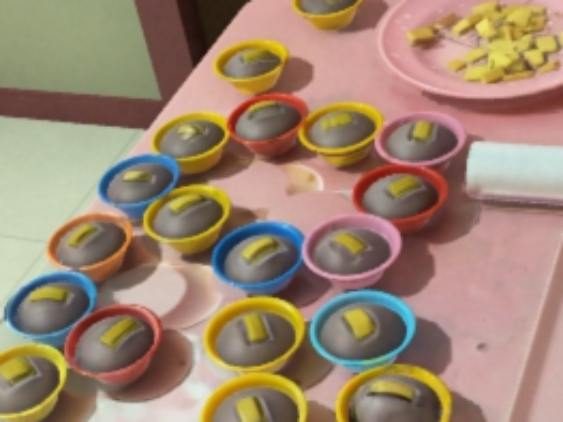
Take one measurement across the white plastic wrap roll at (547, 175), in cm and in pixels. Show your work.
Actual size ≈ 4.5 cm
Opposite edges: (546, 203), (550, 146)
Size in pixels = √((550 − 546)² + (203 − 146)²) = 57 px
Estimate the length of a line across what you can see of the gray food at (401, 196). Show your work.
Actual size ≈ 6.0 cm
Opposite edges: (364, 196), (438, 196)
Size in pixels = 438 − 364 = 74 px
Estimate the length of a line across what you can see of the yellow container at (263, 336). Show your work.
Actual size ≈ 7.6 cm
Opposite edges: (203, 336), (303, 336)
Size in pixels = 303 − 203 = 100 px
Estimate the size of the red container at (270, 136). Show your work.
Actual size ≈ 7.0 cm
Opposite edges: (227, 125), (301, 125)
Size in pixels = 301 − 227 = 74 px
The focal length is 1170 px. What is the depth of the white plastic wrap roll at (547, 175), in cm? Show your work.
Distance = focal length × actual size ÷ size in pixels = 1170 × 4.5 ÷ 57 = 92.4 cm
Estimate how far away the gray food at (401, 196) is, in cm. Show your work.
Distance = focal length × actual size ÷ size in pixels = 1170 × 6.0 ÷ 74 = 94.9 cm
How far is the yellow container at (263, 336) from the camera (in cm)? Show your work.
Distance = focal length × actual size ÷ size in pixels = 1170 × 7.6 ÷ 100 = 88.9 cm
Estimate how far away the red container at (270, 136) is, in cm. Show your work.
Distance = focal length × actual size ÷ size in pixels = 1170 × 7.0 ÷ 74 = 110.7 cm
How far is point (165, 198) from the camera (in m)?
1.027
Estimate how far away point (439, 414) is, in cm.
77.6
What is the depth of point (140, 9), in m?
2.266
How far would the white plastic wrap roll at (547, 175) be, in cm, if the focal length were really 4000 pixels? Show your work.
Distance = focal length × actual size ÷ size in pixels = 4000 × 4.5 ÷ 57 = 315.8 cm
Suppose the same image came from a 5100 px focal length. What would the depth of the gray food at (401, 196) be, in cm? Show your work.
Distance = focal length × actual size ÷ size in pixels = 5100 × 6.0 ÷ 74 = 413.5 cm
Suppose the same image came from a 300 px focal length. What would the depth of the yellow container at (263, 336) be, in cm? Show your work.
Distance = focal length × actual size ÷ size in pixels = 300 × 7.6 ÷ 100 = 22.8 cm
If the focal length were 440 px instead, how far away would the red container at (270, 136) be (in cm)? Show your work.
Distance = focal length × actual size ÷ size in pixels = 440 × 7.0 ÷ 74 = 41.6 cm
